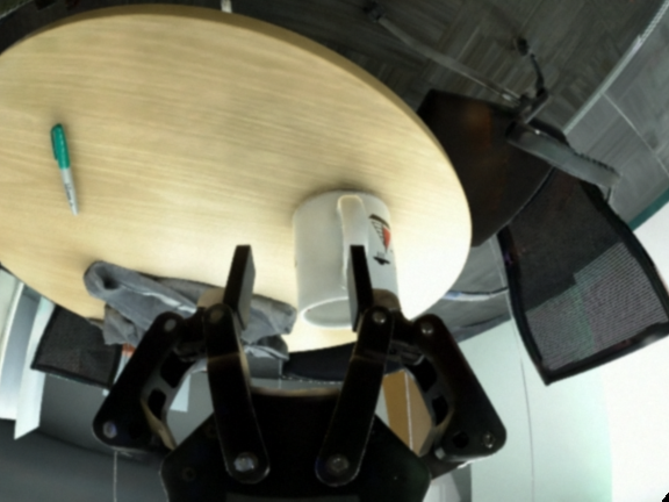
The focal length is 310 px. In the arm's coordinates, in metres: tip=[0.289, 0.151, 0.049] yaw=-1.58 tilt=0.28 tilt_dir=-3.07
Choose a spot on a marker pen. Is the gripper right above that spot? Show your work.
Marker pen: at (65, 174)
Where the gripper would land: (300, 123)
Offset right in the image ≈ -0.229 m
Offset up in the image ≈ -0.025 m
Image right, in the arm's axes = (cos(yaw), sin(yaw)) = (cos(-1.58), sin(-1.58)) = (-0.009, -1.000)
Image up, in the arm's axes = (-sin(yaw), cos(yaw)) = (1.000, -0.009)
Move = offset right × image right + offset up × image up = -0.229 × (-0.009, -1.000) + (-0.025) × (1.000, -0.009) = (-0.023, 0.229) m
Target = tip + move = (0.289, 0.151) + (-0.023, 0.229) = (0.266, 0.380) m
Length of the move = √((-0.023)² + 0.229²) = 0.230 m
Lined up (within 0.02 m)? 0.230 ≥ 0.02, so no
